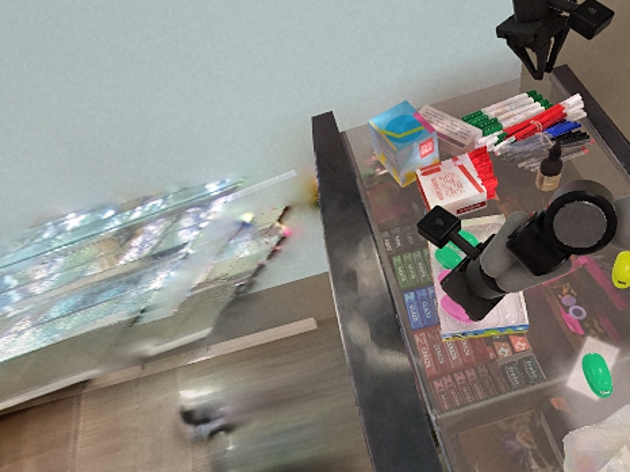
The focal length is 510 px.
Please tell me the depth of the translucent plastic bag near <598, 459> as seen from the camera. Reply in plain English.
Estimated at 21.9 inches.

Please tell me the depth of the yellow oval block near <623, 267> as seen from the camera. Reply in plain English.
Estimated at 28.1 inches.

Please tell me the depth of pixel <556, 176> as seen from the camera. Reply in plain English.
Estimated at 32.0 inches.

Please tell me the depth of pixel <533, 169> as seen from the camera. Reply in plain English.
Estimated at 34.5 inches.

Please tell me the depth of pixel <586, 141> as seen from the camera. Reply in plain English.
Estimated at 34.5 inches.

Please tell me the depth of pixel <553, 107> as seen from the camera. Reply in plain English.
Estimated at 35.8 inches.

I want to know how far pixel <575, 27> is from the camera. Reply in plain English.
It's roughly 25.6 inches from the lens.

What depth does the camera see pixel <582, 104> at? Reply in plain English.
I'd estimate 35.4 inches.

